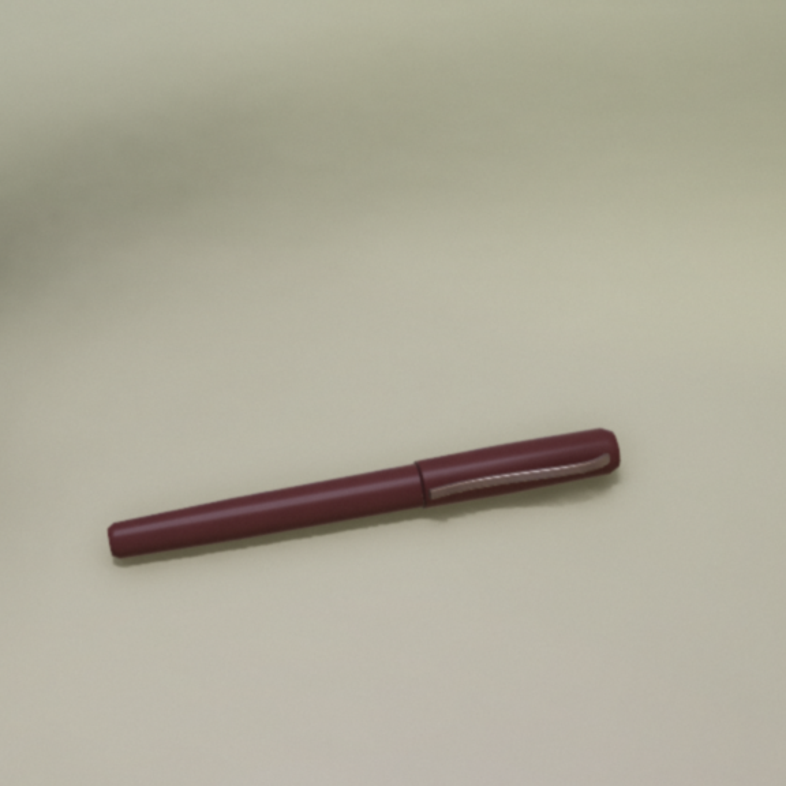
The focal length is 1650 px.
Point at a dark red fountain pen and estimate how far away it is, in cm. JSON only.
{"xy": [556, 468], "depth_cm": 44.3}
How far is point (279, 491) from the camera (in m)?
0.44
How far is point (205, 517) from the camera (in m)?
0.44
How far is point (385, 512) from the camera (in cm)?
44.7
